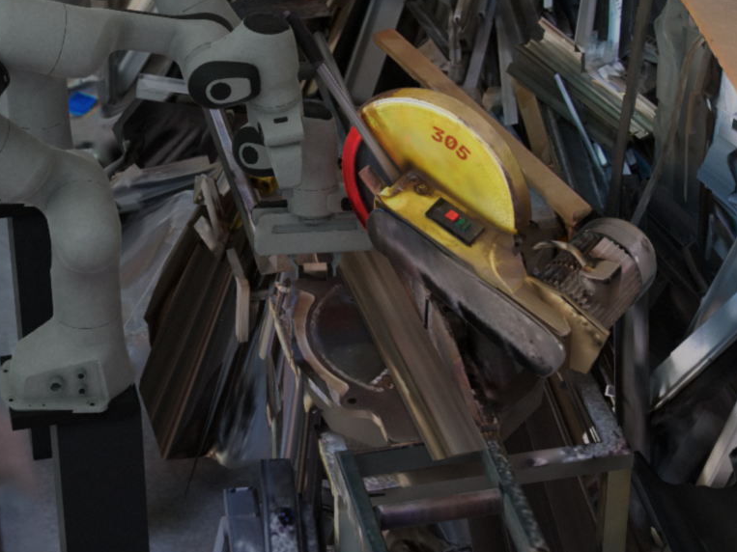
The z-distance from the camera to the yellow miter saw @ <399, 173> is 13.4 feet.
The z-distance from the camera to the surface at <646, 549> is 14.7 feet.
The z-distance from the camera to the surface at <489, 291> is 12.8 feet.
